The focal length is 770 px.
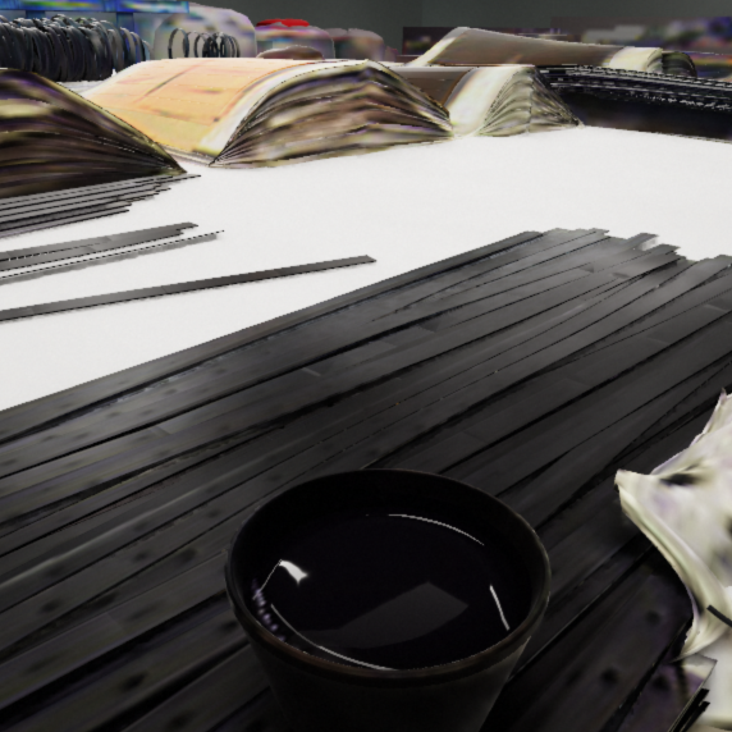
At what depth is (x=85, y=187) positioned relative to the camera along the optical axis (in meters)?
0.696

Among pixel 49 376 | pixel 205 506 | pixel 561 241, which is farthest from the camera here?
pixel 561 241

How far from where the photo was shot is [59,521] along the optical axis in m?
0.228

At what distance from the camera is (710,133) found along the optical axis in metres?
1.112

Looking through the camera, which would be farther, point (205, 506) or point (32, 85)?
point (32, 85)

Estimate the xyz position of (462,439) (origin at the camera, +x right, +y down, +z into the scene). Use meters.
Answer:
(0.035, 0.027, 0.281)

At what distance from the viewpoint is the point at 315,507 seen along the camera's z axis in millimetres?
184

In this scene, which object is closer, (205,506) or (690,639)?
(690,639)

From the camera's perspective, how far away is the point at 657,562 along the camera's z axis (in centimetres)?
21.5

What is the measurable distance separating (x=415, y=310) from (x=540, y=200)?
13.85 inches

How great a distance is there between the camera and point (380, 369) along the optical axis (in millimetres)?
331

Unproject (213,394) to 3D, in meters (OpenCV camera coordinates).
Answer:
(-0.061, 0.011, 0.309)

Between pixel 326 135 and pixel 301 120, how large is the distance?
0.044 m

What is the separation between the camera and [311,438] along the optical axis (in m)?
0.276

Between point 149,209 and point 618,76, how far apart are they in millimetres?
934

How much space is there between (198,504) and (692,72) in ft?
5.071

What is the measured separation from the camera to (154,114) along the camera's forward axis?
0.988m
